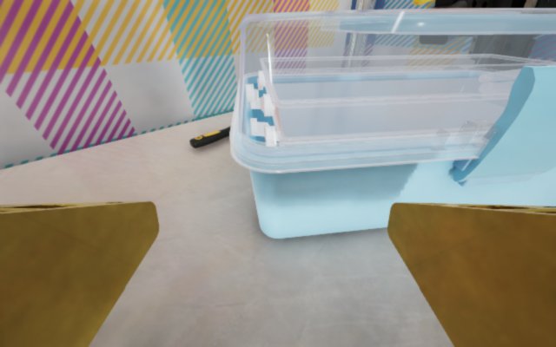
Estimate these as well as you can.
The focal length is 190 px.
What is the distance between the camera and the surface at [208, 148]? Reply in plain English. The surface at [208, 148] sits about 22.4 cm away.
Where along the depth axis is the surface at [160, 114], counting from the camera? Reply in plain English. 29.1 cm, roughly.
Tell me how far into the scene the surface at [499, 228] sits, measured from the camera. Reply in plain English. Approximately 4.1 cm.
